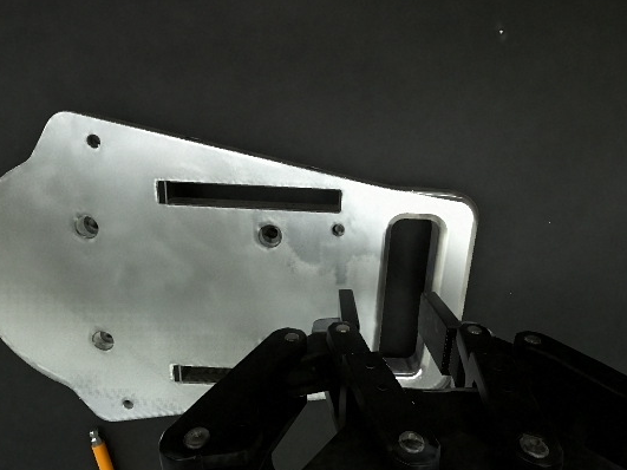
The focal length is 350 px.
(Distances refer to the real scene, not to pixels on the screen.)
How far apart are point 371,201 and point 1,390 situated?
28.8 cm

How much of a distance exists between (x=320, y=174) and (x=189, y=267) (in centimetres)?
9.0

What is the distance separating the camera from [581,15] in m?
0.177

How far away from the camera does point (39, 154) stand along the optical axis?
18.8cm

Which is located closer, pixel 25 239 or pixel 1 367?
pixel 25 239

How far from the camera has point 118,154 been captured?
18.6 centimetres

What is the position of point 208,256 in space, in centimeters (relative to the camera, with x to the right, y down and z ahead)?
(-5.8, 1.2, 19.8)

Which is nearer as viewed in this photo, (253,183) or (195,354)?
(253,183)

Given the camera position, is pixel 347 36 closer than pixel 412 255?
Yes

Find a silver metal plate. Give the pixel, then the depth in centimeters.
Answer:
[93, 318], 21.2 centimeters

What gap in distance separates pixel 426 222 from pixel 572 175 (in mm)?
85

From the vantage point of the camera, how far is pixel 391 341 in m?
0.230

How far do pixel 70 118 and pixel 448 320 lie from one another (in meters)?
0.203

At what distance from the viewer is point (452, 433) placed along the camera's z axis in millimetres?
83

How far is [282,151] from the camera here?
202 mm

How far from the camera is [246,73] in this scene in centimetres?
19.3

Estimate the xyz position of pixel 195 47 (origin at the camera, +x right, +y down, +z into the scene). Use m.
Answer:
(-0.062, -0.098, 0.191)

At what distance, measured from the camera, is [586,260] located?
0.210 metres
